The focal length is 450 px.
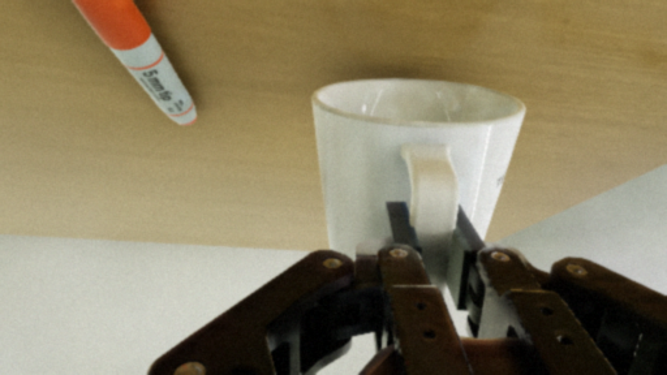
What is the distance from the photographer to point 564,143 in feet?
1.083

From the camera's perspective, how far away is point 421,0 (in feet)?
0.654

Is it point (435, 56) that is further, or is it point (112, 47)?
point (435, 56)

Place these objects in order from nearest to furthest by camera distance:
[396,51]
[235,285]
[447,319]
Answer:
1. [447,319]
2. [396,51]
3. [235,285]

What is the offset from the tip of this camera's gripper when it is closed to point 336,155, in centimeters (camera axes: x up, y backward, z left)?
(2.8, -1.9, 3.1)

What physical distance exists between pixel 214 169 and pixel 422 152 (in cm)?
27.1

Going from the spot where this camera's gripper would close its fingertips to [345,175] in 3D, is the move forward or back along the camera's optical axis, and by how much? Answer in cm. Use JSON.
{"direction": "forward", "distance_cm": 1.9}

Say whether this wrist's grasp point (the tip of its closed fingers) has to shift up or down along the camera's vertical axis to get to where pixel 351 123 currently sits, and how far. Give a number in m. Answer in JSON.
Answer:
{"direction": "up", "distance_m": 0.040}

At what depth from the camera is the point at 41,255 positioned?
0.653 m

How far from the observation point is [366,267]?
5.00 inches

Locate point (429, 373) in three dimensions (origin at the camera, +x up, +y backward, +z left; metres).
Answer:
(-0.032, -0.077, -0.016)

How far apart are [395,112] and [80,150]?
10.34 inches

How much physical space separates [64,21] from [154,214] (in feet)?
1.114

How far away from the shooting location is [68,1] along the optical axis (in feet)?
0.672

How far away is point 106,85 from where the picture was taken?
0.270m

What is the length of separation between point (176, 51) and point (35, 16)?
0.211ft

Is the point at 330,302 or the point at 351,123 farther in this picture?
the point at 351,123

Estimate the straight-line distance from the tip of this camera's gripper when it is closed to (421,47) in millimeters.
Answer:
106

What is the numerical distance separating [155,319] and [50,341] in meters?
0.138

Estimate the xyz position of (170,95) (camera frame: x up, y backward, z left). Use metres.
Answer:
(0.052, -0.252, 0.092)

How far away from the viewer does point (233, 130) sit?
0.322 metres

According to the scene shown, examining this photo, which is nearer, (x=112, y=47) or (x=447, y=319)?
(x=447, y=319)

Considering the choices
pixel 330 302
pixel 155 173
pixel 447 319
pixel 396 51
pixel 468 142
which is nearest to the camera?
pixel 447 319

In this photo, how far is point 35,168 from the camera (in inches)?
15.72

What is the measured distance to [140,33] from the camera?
0.203m

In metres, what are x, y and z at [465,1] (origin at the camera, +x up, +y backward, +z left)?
(0.083, -0.199, -0.059)

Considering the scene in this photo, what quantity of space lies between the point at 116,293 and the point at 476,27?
62.5 cm
